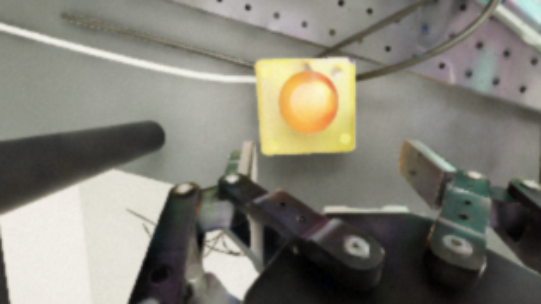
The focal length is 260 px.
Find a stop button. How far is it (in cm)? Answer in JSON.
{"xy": [287, 114], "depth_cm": 16.1}
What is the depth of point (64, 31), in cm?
24.0
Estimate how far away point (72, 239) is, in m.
1.067
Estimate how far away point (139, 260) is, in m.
1.075
